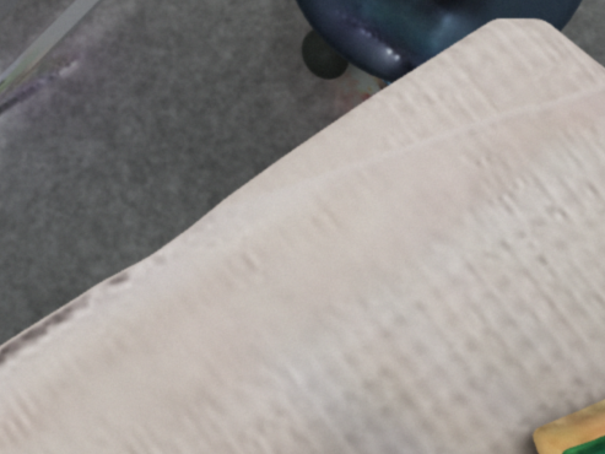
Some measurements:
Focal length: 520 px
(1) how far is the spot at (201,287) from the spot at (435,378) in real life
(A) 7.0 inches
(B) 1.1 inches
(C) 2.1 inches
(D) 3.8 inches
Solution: (D) 3.8 inches
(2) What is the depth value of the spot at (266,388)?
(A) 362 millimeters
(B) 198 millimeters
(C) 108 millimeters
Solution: (B) 198 millimeters
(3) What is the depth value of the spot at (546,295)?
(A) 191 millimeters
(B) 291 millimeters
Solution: (A) 191 millimeters
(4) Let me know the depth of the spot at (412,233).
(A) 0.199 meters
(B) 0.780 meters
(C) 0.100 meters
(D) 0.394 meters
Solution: (A) 0.199 meters
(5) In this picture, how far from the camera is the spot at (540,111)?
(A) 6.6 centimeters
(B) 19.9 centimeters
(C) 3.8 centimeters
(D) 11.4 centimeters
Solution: (B) 19.9 centimeters
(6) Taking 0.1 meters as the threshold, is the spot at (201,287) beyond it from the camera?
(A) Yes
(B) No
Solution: (A) Yes
